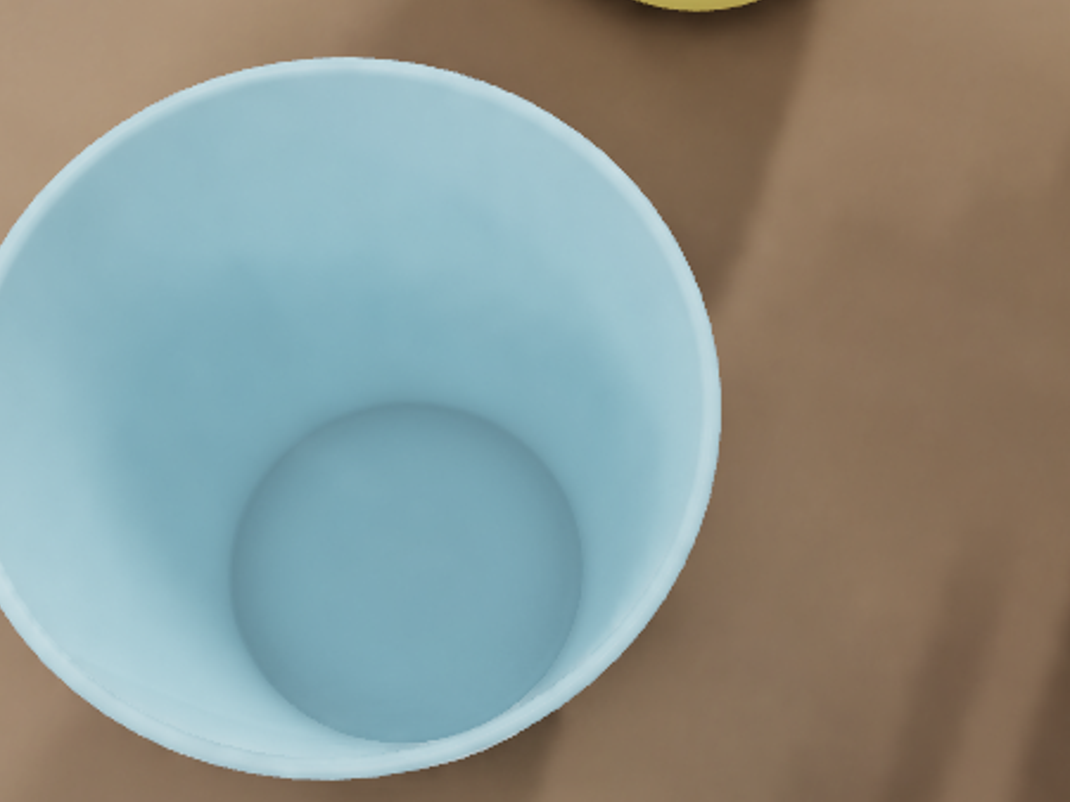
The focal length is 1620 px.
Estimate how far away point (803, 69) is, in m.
0.270
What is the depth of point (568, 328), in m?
0.202
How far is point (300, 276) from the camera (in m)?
0.204
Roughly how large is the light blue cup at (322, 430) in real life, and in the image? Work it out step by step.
Real span ≈ 7.3 cm
Opposite edges: (67, 685), (601, 152)
Apparent span = √((601 - 67)² + (685 - 152)²) = 754 px
